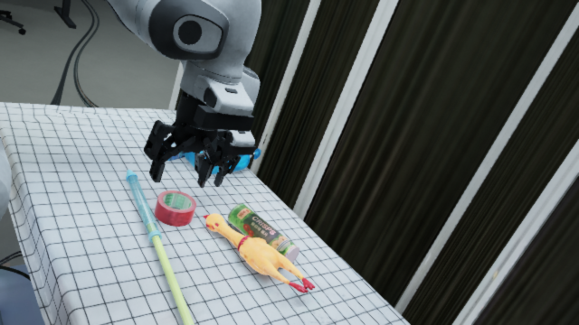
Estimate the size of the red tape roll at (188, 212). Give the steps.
True span ≈ 9.8 cm
Edge pixels: (156, 203), (193, 213)
Span in the image = √((193 - 156)² + (213 - 203)²) = 38 px
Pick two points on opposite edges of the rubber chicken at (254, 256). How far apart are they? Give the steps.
True span ≈ 6.8 cm
Edge pixels: (248, 265), (266, 243)
Span in the image = √((266 - 248)² + (265 - 243)²) = 28 px
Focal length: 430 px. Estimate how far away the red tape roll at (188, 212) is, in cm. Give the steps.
Depth = focal length · true span / span in the image = 430 · 9.8 / 38 = 110.9 cm
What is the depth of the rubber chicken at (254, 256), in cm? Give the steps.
Depth = focal length · true span / span in the image = 430 · 6.8 / 28 = 104.4 cm
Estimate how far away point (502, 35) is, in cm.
128.8
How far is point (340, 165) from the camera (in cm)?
151.0
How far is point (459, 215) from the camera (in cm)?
149.6
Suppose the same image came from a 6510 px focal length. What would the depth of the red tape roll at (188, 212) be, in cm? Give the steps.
Depth = focal length · true span / span in the image = 6510 · 9.8 / 38 = 1678.9 cm
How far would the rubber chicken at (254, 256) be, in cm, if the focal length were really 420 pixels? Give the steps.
Depth = focal length · true span / span in the image = 420 · 6.8 / 28 = 102.0 cm
